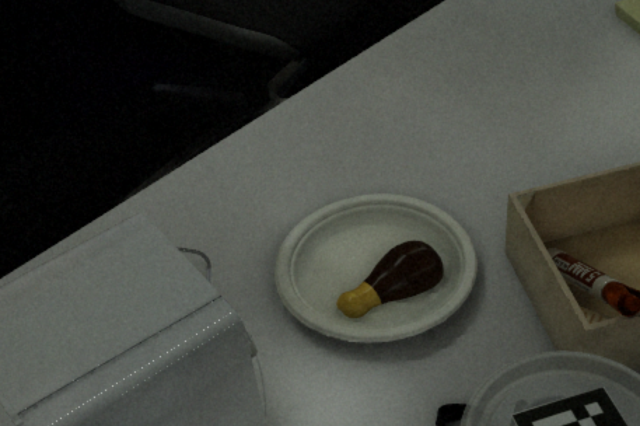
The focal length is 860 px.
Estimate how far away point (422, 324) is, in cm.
59.8
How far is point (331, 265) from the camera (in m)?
0.663
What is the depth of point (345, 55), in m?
2.244
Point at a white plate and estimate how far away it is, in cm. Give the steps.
Pixel: (318, 244)
Edge pixels: (274, 268), (477, 268)
Size in the image = 477 − 274 = 203 px
Physical size ≈ 15.1 cm
Distance from the camera = focal length × physical size / size in the image = 860 × 15.1 / 203 = 64.0 cm
